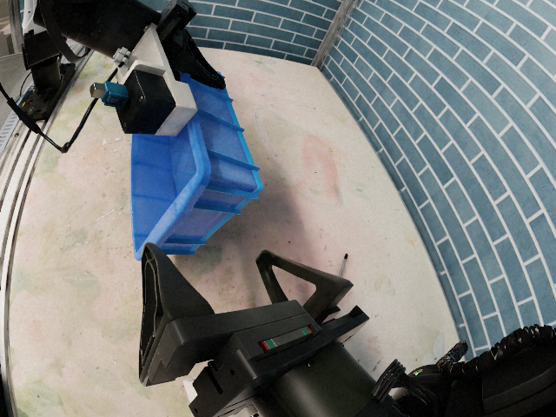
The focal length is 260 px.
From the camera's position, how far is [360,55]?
0.641m

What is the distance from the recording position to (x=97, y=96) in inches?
4.40

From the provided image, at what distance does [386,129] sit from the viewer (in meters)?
0.594

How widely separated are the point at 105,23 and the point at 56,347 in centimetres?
32.4

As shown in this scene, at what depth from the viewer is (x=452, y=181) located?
17.07 inches

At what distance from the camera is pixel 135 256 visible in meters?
0.207

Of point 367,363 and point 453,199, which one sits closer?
point 367,363

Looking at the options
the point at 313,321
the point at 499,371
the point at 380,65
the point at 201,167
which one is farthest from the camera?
the point at 380,65

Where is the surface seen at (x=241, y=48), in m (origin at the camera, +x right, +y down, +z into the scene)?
(-0.119, -0.517, 0.710)

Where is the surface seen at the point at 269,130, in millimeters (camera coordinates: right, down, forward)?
(-16, -153, 490)

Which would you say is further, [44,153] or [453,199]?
[453,199]

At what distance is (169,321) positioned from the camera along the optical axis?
0.075 metres

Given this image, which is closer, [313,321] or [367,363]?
[313,321]

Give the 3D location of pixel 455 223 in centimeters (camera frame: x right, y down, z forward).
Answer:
(35.7, 3.1, 43.0)

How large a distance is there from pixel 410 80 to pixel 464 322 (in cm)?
55.3

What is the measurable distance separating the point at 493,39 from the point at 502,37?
0.80 inches

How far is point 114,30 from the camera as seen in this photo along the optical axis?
0.136 meters

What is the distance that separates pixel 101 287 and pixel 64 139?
0.272m

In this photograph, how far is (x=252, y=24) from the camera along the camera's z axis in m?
0.645

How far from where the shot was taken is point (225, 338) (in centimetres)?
8.1

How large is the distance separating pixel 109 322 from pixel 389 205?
20.35 inches

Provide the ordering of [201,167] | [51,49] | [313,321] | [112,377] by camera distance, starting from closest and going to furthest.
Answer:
[313,321] < [201,167] < [112,377] < [51,49]

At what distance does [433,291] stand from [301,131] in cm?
42.0
